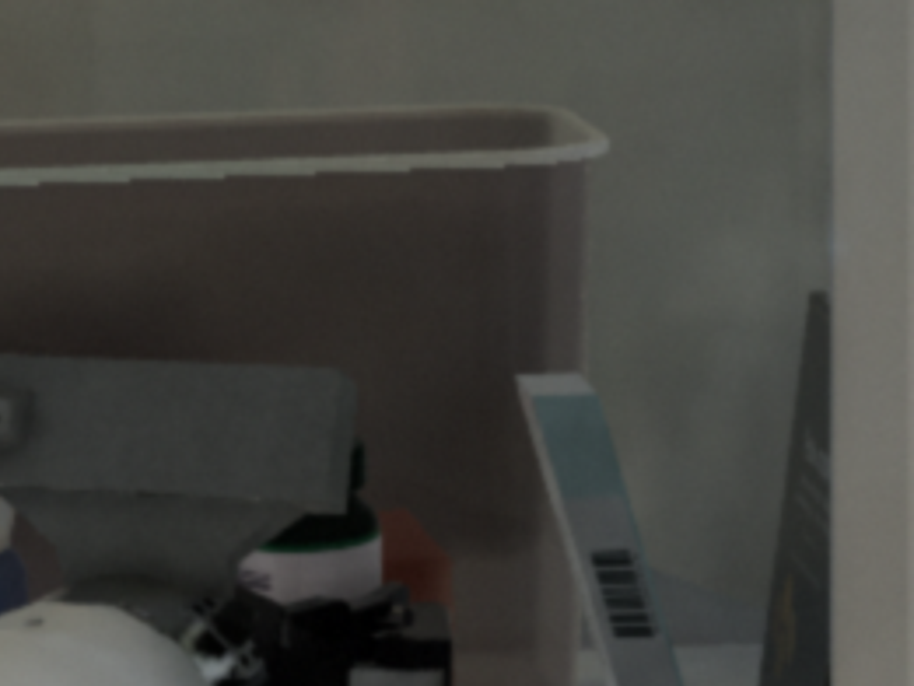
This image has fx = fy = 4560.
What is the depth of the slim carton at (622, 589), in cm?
143.7
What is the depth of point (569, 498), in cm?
143.5
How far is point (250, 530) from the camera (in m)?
1.250
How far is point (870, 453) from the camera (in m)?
1.003
